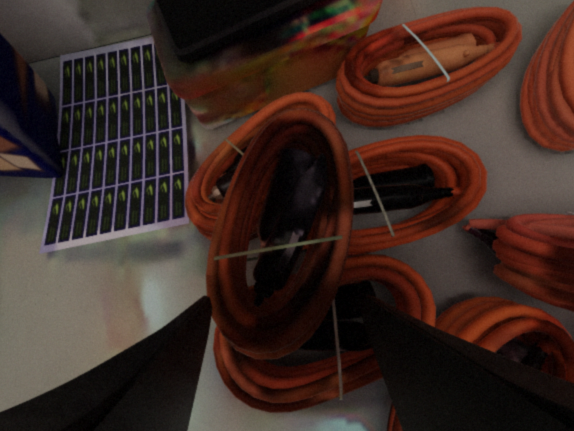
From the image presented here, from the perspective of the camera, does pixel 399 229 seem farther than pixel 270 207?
Yes

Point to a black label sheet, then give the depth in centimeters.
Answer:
(136, 104), 25.3 centimeters

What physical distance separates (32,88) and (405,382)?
14.57 inches

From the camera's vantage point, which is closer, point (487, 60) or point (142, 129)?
point (487, 60)

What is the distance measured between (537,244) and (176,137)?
28.9 cm

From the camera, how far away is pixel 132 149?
0.245 m

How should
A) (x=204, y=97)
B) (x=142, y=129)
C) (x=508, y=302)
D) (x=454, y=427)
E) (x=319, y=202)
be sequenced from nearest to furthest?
1. (x=454, y=427)
2. (x=319, y=202)
3. (x=508, y=302)
4. (x=204, y=97)
5. (x=142, y=129)

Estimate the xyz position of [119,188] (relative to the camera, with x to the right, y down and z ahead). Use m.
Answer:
(-0.172, -0.026, 0.238)

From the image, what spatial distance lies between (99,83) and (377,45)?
0.279 metres

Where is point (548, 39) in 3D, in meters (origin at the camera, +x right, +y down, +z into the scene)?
(0.207, -0.141, 0.233)

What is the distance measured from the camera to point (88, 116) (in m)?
0.252

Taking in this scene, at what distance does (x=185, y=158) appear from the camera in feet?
0.797

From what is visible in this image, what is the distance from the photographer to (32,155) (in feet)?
0.687

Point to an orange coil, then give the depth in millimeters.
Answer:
[320,193], 149 millimeters

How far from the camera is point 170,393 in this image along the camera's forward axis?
0.066m

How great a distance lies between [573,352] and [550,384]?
149 millimetres

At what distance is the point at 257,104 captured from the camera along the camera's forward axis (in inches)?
9.72

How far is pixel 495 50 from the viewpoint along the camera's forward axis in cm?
21.3

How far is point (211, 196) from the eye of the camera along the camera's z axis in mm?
199
